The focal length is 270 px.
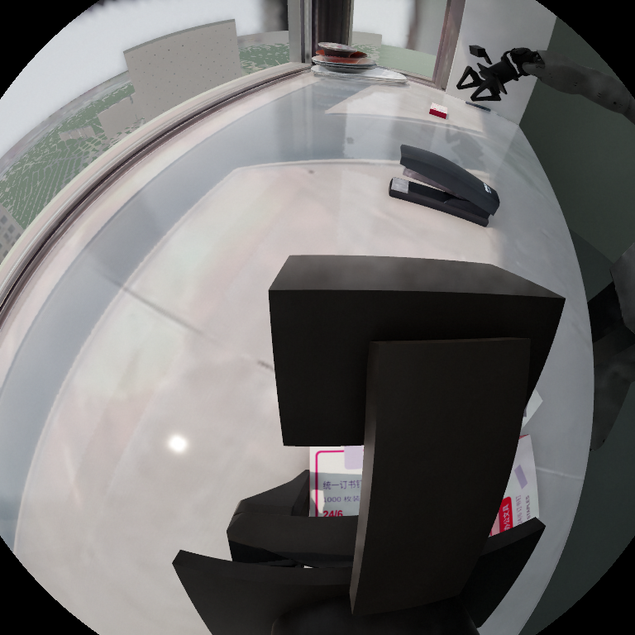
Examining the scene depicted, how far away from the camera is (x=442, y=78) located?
21.30 inches

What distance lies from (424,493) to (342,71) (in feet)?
2.888

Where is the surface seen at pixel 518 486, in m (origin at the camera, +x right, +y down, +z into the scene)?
(0.136, 0.115, 0.117)

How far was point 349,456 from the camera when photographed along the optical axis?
13.6 cm

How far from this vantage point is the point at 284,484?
99mm

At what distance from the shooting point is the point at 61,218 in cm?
24.7

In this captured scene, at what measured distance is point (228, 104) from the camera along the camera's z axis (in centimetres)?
43.4

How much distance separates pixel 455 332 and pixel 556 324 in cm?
1.9

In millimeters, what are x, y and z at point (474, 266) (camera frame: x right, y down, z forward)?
(29, -9, 43)

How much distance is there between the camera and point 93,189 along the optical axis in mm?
276

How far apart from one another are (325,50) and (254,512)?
94.5 centimetres

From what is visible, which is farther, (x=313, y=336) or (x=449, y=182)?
(x=449, y=182)

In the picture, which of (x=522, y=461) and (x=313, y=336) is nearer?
(x=313, y=336)

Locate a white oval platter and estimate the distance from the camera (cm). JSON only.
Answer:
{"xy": [390, 76], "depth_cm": 54.6}

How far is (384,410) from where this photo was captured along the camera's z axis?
25 mm

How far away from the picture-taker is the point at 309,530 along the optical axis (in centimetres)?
6.1

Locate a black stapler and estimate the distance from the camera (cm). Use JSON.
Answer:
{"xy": [454, 181], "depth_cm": 21.6}

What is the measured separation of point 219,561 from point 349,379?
0.200 ft

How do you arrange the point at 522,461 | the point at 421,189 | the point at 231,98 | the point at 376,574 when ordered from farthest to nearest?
the point at 231,98
the point at 421,189
the point at 522,461
the point at 376,574
